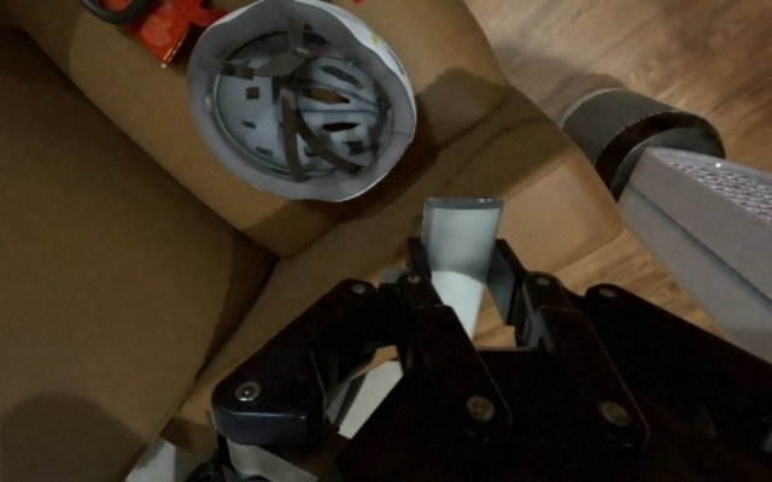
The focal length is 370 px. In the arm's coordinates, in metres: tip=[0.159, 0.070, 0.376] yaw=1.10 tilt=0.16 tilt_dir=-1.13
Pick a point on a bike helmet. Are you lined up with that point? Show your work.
Bike helmet: at (278, 162)
Spot straight below the gripper: (438, 101)
Offset right in the image ≈ -0.199 m
Offset up in the image ≈ -0.069 m
Image right, in the arm's axes = (cos(yaw), sin(yaw)) = (cos(1.10), sin(1.10)) = (0.454, 0.891)
Image up, in the arm's axes = (-sin(yaw), cos(yaw)) = (-0.891, 0.454)
Move = offset right × image right + offset up × image up = -0.199 × (0.454, 0.891) + (-0.069) × (-0.891, 0.454) = (-0.029, -0.209) m
Goal = tip + move = (0.159, 0.070) + (-0.029, -0.209) = (0.130, -0.139) m
Length of the move = √((-0.029)² + (-0.209)²) = 0.211 m
Lined up (within 0.02 m)? 0.211 ≥ 0.02, so no
